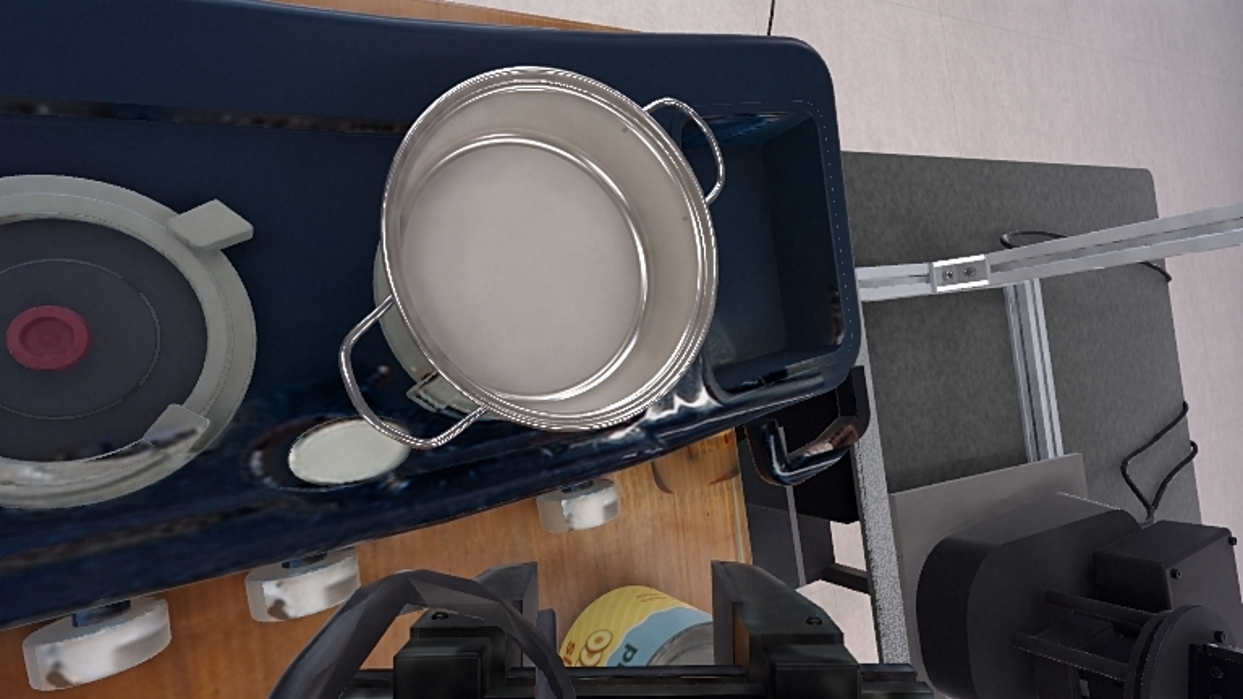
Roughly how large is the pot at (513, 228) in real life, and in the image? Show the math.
Actual size ≈ 10.0 cm
Edges: (503, 418), (593, 79)
Size in the image = √((593 − 503)² + (418 − 79)²) = 351 px
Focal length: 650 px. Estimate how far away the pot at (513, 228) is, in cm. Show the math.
Depth = focal length × actual size ÷ size in the image = 650 × 10.0 ÷ 351 = 18.5 cm
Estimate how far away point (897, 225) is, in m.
0.438
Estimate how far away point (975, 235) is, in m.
0.480
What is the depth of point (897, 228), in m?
0.438
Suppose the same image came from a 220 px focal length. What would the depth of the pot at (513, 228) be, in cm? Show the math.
Depth = focal length × actual size ÷ size in the image = 220 × 10.0 ÷ 351 = 6.3 cm
